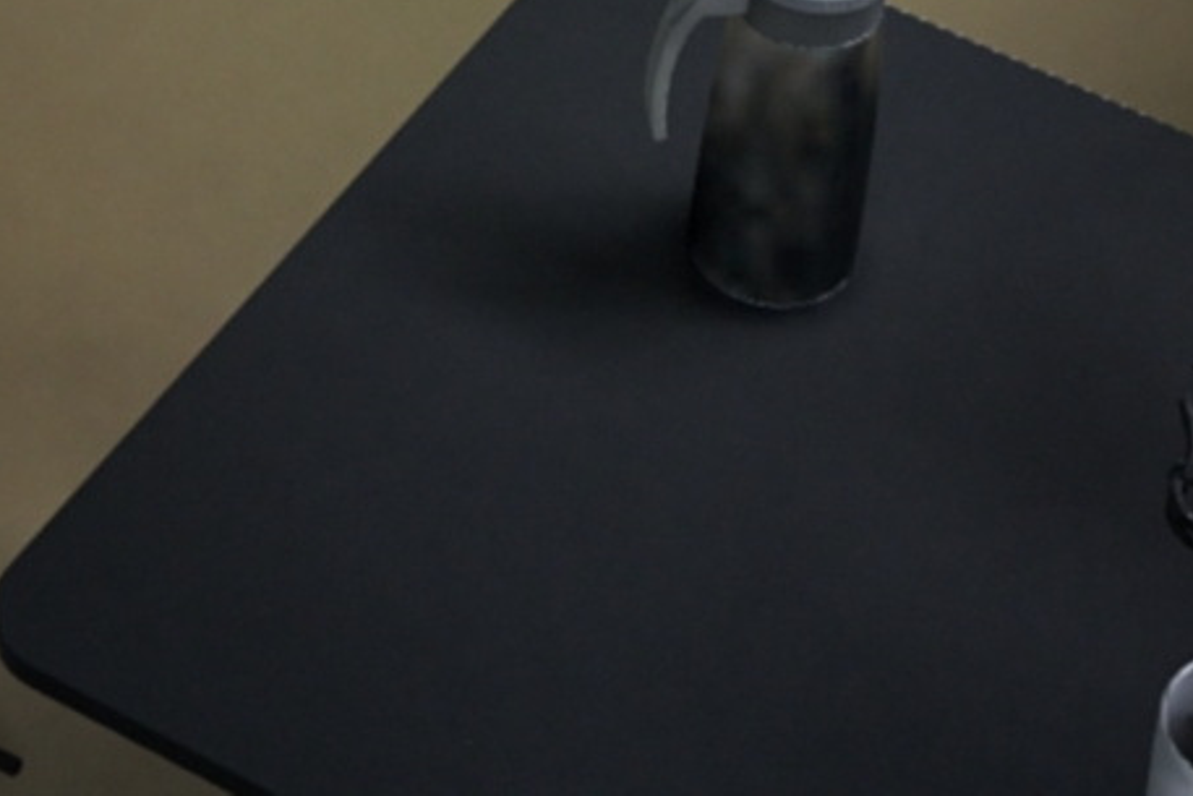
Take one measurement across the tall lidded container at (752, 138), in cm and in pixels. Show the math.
Physical size ≈ 12.3 cm
Opposite edges: (647, 123), (871, 155)
Size in the image = √((871 − 647)² + (155 − 123)²) = 226 px
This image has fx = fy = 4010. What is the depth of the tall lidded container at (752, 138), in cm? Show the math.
Distance = focal length × physical size ÷ size in the image = 4010 × 12.3 ÷ 226 = 218.2 cm
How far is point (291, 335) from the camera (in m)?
2.180
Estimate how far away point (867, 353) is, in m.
2.201
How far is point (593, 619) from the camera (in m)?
2.052
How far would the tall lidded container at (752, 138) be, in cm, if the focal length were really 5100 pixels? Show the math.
Distance = focal length × physical size ÷ size in the image = 5100 × 12.3 ÷ 226 = 277.6 cm
